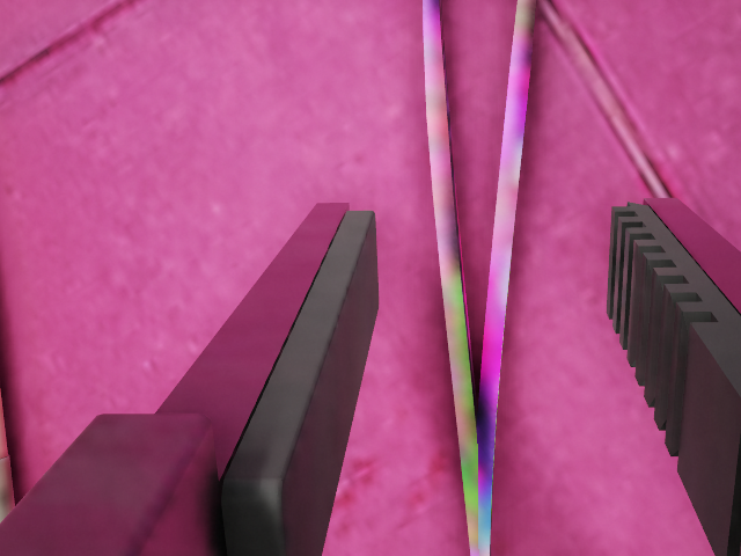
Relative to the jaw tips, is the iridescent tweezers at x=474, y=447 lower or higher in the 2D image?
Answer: Lower
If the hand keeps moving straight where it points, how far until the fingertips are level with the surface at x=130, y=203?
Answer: 1.1 inches
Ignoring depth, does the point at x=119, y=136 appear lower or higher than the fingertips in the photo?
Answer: Higher
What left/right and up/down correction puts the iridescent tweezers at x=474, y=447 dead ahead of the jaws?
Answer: Left 0.1 inches, down 1.1 inches
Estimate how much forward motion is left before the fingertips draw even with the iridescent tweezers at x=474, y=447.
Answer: 0.2 inches
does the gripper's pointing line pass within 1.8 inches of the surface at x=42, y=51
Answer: No
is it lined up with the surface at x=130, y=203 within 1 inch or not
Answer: No
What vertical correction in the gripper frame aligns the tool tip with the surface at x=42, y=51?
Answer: Up 0.7 inches
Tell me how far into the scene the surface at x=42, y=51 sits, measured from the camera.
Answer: 5.0 inches
